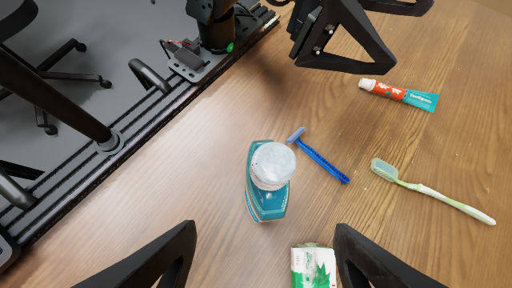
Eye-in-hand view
Q: how far to strafe and how far to raise or lower to aim at pixel (13, 86)
Use inches. Answer in JSON. Positive means right and down.
A: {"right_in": -8.6, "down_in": -2.6}
Q: Please identify which of the blue razor at (346, 179) and pixel (273, 269) is closest to the gripper fingertips. Answer in JSON.
A: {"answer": "pixel (273, 269)"}
Q: Along the approach direction, how far must the gripper still advance to reach pixel (13, 86)? Use inches. Answer in JSON.
A: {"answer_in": 3.8}
Q: From the tips of the fingers, how far forward along the approach axis is pixel (448, 192)? Use inches. Answer in JSON.
A: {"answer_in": 8.1}
